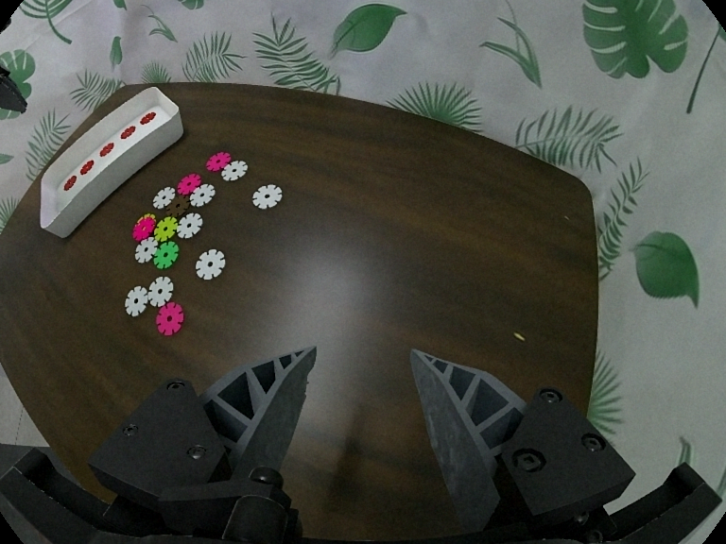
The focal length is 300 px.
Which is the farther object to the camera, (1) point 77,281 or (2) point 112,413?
(1) point 77,281

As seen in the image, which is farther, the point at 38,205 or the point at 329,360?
the point at 38,205

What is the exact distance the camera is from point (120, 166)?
0.292m

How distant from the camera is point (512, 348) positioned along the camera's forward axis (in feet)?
0.783

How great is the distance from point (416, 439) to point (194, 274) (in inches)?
9.79

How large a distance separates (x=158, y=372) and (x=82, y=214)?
272mm

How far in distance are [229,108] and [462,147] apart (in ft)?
1.124

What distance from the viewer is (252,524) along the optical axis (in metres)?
0.018

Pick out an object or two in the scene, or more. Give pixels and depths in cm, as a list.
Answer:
- white snowflake block (186, 232): 27.7 cm
- pink snowflake block (178, 310): 24.2 cm
- white storage tray (54, 197): 29.9 cm
- green snowflake block (166, 261): 26.3 cm

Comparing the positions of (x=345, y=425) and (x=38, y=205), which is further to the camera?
(x=38, y=205)

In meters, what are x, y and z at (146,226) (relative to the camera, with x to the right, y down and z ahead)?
(-0.246, -0.052, 0.278)

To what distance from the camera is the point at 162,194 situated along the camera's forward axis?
301 mm

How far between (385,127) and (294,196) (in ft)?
0.508

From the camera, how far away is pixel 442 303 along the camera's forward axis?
0.255m

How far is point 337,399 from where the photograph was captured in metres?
0.219

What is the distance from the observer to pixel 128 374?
0.214 m

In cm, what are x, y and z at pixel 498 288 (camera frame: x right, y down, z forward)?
(12.8, 1.6, 26.3)

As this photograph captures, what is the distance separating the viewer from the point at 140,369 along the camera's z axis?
0.217 meters
